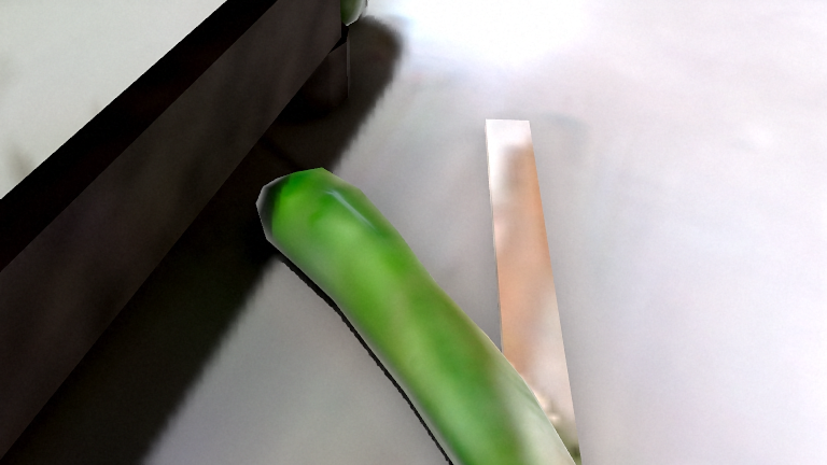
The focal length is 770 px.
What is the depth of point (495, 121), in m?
0.189
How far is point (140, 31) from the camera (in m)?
0.089
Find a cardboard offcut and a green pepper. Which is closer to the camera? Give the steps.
Cardboard offcut: pixel (528, 248), depth ~ 15.5 cm
Green pepper: pixel (442, 383), depth ~ 11.8 cm
Compare the depths: 11.8 < 15.5
Answer: green pepper
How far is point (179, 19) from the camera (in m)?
0.097
